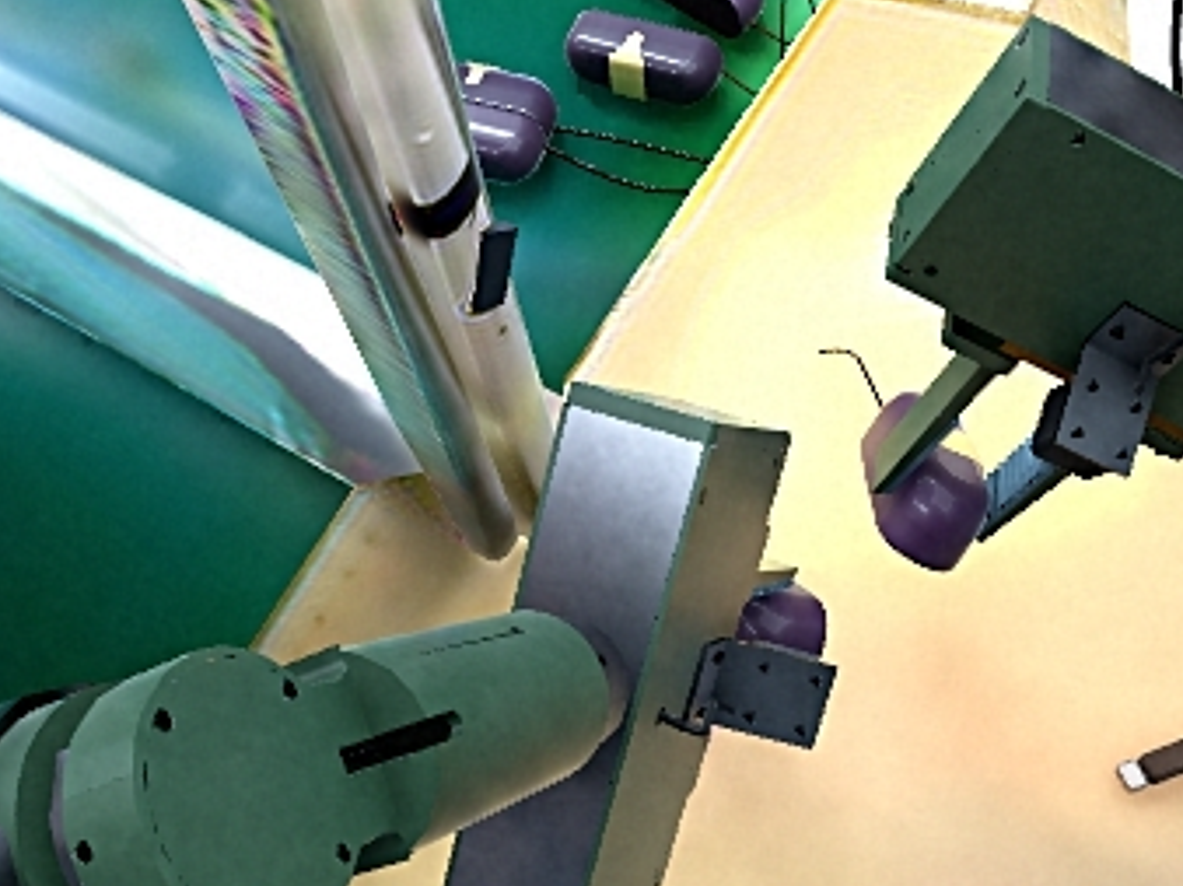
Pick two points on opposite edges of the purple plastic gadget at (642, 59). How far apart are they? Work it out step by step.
True size ≈ 9.9 cm
Opposite edges: (567, 41), (720, 79)
Size in pixels = √((720 − 567)² + (79 − 41)²) = 158 px
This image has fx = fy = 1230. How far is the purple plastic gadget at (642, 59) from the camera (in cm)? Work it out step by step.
Distance = focal length × true size / size in pixels = 1230 × 9.9 / 158 = 77.1 cm
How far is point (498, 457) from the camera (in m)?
0.544
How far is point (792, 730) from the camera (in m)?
0.373
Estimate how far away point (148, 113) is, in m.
0.828
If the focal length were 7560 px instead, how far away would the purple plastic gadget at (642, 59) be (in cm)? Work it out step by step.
Distance = focal length × true size / size in pixels = 7560 × 9.9 / 158 = 473.7 cm
